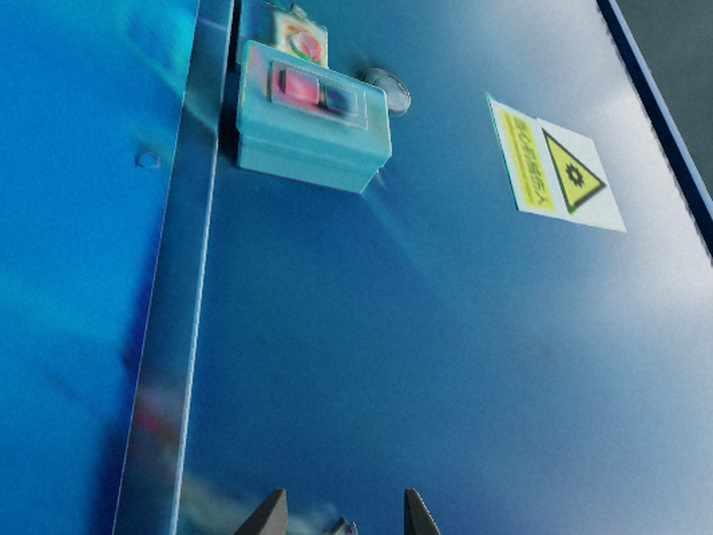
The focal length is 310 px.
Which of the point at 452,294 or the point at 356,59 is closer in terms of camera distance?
the point at 452,294

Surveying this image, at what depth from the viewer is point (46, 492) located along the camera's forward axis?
0.402 ft

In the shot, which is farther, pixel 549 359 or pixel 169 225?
pixel 549 359

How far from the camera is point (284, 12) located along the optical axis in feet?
0.894

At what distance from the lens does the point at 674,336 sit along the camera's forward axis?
36.2 centimetres

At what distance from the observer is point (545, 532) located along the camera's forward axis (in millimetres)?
214

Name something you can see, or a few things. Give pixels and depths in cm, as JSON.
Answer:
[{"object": "light blue switch box", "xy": [285, 135], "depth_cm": 18.6}]

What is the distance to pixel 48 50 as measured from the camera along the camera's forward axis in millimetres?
176

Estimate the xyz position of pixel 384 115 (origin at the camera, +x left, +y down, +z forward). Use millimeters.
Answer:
(-20, -105, 216)

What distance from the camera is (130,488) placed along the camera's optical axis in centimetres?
13.3

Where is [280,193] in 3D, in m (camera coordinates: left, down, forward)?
(0.053, -0.052, 0.225)

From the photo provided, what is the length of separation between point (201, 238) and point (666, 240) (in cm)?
60.7

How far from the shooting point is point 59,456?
0.127 metres

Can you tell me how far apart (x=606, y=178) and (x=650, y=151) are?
0.702 feet

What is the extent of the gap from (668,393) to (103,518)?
0.478 metres

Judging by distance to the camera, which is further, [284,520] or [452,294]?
[452,294]

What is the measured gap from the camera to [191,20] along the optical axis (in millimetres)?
218

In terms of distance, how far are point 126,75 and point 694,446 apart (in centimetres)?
58.4
